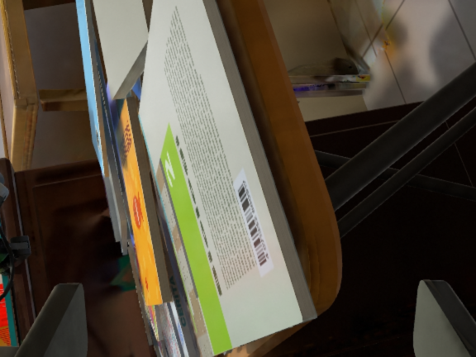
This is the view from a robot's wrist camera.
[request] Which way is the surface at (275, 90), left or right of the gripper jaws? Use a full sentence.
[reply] For alignment with the surface at (275, 90), the direction of travel is right.
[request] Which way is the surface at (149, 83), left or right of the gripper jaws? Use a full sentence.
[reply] For alignment with the surface at (149, 83), the direction of travel is left.
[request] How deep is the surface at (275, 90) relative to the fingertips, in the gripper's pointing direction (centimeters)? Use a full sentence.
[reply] The approach depth from the fingertips to the surface at (275, 90) is about 11.2 centimeters.
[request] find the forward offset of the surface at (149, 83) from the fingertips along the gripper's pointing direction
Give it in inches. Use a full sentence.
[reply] Counting only the direction the gripper points, the surface at (149, 83) is ahead of the jaw tips by 8.6 inches.
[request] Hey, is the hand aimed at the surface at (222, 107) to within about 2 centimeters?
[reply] no
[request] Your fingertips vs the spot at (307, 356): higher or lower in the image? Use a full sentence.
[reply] In the image, the fingertips appear higher than the spot at (307, 356).
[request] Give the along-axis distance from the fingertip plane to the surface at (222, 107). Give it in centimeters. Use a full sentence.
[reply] The remaining forward travel before the fingers are even with the surface at (222, 107) is 7.6 centimeters.
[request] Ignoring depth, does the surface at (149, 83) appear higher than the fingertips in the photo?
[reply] Yes.
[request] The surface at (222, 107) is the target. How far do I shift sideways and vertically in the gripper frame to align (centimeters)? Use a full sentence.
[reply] To line the gripper up with the surface at (222, 107) in its own frame, it should move 0.8 centimeters to the left and 3.7 centimeters up.
